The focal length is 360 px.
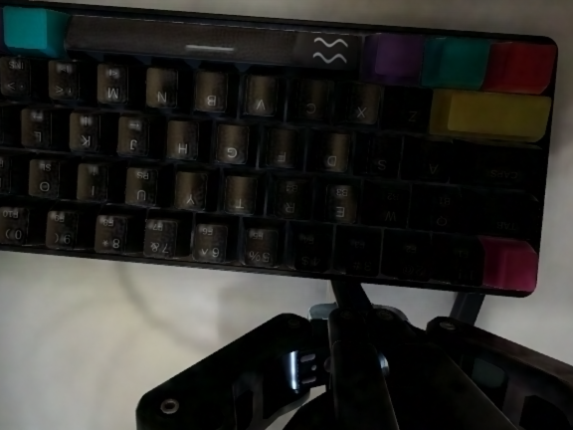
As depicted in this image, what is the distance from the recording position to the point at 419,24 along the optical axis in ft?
0.54

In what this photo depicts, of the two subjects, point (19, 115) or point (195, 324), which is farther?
point (195, 324)

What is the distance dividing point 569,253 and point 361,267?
113mm

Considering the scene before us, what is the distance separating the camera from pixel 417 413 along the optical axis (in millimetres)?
86

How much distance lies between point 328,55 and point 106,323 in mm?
161

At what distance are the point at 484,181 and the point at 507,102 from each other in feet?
0.10

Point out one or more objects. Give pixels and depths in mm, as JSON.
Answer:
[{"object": "black keyboard", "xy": [349, 109], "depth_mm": 139}]

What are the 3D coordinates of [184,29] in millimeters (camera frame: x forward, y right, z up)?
(137, -39, 71)

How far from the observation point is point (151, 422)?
76 millimetres

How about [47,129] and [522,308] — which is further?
[522,308]

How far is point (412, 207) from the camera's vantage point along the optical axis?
0.484ft

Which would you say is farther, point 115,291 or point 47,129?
point 115,291

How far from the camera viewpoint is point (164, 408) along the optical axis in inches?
3.11

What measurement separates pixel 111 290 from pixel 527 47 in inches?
8.05

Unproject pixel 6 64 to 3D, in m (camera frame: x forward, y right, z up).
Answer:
(0.133, -0.108, 0.058)

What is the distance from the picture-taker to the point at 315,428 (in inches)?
3.14

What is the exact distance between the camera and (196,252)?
5.32 inches

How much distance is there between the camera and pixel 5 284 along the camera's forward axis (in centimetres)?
17.4
